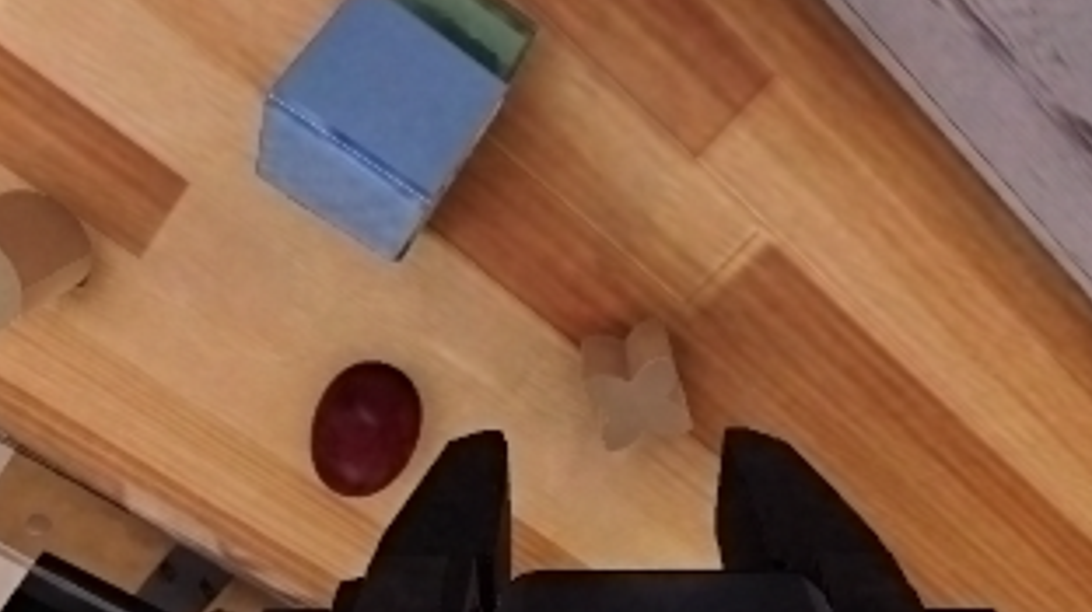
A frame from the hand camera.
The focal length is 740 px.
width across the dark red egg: 3.1 cm
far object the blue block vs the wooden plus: The wooden plus
